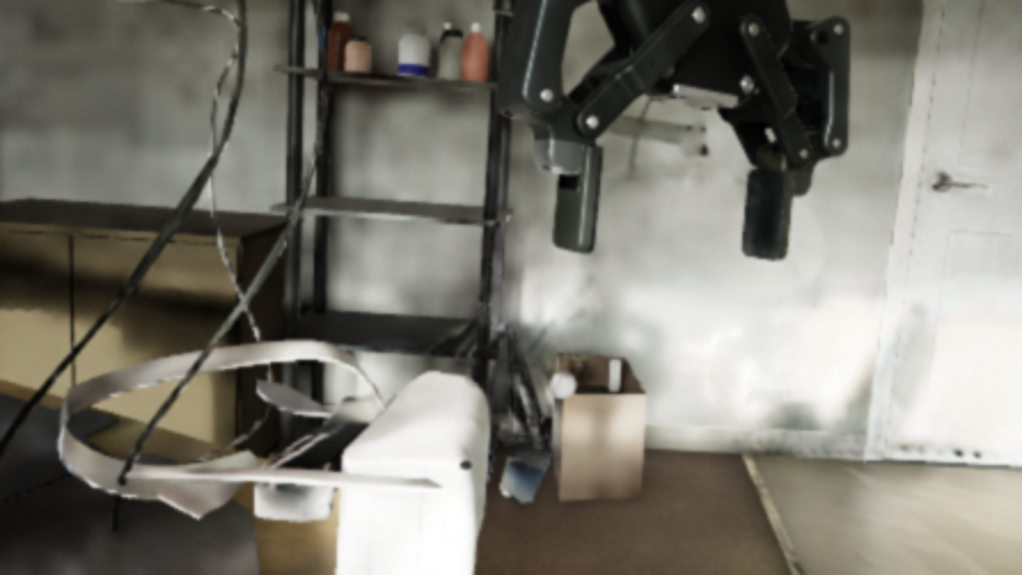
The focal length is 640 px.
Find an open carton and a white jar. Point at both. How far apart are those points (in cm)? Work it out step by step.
Open carton: at (615, 459), depth ≈ 177.4 cm
White jar: at (413, 44), depth ≈ 164.0 cm
Difference in the image plane ≈ 123.6 cm
Depth difference = 177.4 - 164.0 = 13.4 cm
Distance = sqrt(difference in the image plane^2 + depth difference^2) = sqrt(123.6^2 + 13.4^2) = 124.3 cm
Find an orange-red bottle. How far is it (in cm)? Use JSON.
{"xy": [480, 49], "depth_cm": 168.2}
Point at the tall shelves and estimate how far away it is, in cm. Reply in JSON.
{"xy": [342, 331], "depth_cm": 180.6}
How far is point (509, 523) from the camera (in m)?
1.642
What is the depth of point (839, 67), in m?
0.268
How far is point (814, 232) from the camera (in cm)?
203.3
